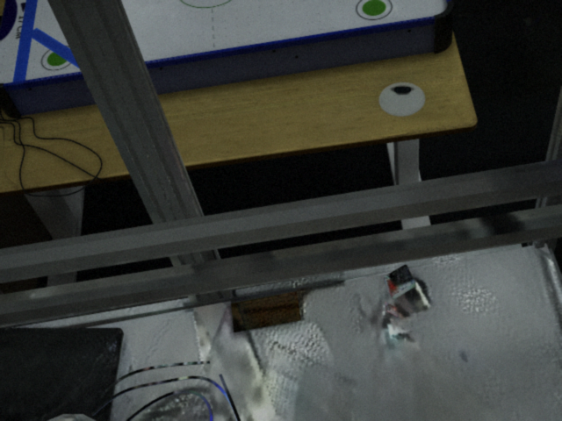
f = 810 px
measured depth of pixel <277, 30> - 1.74m
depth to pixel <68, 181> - 1.69m
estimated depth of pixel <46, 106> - 1.80m
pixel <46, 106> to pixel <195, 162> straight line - 0.39m
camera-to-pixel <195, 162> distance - 1.67m
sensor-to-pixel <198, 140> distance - 1.70m
